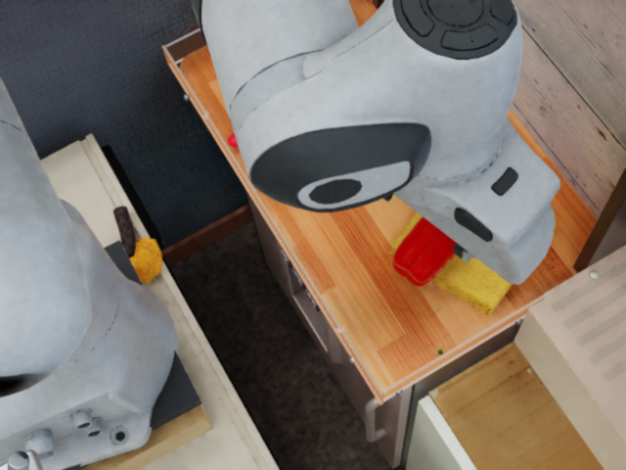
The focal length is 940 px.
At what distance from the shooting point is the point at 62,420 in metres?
0.748

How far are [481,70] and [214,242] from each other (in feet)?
3.083

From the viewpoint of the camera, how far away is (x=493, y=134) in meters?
0.605

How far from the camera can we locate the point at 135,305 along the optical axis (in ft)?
2.440

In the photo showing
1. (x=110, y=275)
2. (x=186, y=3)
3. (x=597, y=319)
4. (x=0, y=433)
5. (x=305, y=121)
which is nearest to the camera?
(x=305, y=121)

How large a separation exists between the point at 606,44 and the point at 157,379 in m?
0.450

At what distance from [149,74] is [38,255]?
22.80 inches

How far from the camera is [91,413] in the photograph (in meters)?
0.757

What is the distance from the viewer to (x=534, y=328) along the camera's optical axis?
2.749ft

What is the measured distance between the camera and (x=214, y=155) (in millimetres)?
1226

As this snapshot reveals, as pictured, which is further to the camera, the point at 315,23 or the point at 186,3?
the point at 186,3

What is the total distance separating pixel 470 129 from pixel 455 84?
0.050 meters

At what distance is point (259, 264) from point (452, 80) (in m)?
0.905

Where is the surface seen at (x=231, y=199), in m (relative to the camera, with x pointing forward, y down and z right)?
(1.351, -0.051, -0.117)

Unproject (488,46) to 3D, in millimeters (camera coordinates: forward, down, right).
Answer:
(512, -102, 95)

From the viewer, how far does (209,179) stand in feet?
4.172

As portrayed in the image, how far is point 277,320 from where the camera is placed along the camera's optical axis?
1.364 metres

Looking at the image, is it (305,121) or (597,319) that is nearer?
(305,121)

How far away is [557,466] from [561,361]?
0.112m

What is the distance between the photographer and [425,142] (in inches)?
21.87

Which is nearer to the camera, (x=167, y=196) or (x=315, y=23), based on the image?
(x=315, y=23)

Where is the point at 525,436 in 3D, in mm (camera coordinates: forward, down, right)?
(876, 187, 198)

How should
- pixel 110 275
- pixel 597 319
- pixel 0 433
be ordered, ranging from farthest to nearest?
1. pixel 597 319
2. pixel 0 433
3. pixel 110 275
